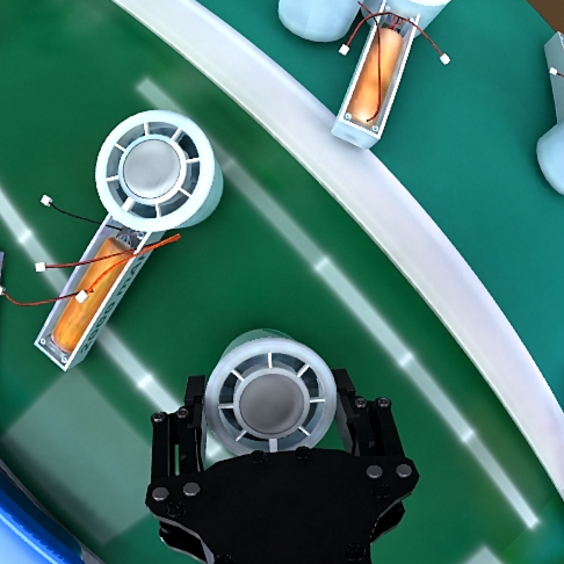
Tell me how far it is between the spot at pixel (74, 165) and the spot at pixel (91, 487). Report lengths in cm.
22.2

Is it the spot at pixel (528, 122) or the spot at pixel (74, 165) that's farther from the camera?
spot at pixel (528, 122)

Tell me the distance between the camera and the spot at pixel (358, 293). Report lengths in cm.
23.7

